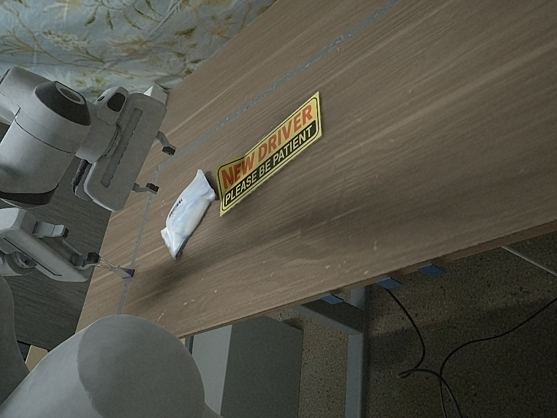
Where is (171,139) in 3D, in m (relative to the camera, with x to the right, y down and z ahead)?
(-0.259, -0.168, 1.543)

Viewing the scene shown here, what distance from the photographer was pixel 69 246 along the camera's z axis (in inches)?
43.24

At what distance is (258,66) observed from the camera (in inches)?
52.03

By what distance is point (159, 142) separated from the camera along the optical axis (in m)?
1.595

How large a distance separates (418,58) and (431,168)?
0.200 m

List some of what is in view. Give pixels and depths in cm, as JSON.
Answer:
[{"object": "white package", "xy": [179, 228], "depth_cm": 122.4}, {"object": "bumper sticker", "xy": [282, 142], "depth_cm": 109.8}, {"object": "binder clip", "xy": [123, 272], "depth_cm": 136.8}]

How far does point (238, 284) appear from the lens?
3.354ft

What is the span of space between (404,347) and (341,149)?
44.67 inches

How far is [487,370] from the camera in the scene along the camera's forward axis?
1678 mm

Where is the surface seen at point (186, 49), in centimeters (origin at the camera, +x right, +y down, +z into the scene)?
(-22.2, -38.6, 154.8)

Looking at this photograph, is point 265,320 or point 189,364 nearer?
point 189,364

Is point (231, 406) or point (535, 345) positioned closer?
point (535, 345)

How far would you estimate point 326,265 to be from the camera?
86.6 centimetres

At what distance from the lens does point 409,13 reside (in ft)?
3.172

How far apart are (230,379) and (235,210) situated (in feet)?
3.461

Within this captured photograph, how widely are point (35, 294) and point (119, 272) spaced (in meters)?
1.481

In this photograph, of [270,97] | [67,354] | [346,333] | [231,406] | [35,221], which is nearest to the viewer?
[67,354]

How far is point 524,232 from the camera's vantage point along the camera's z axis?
65.2 centimetres
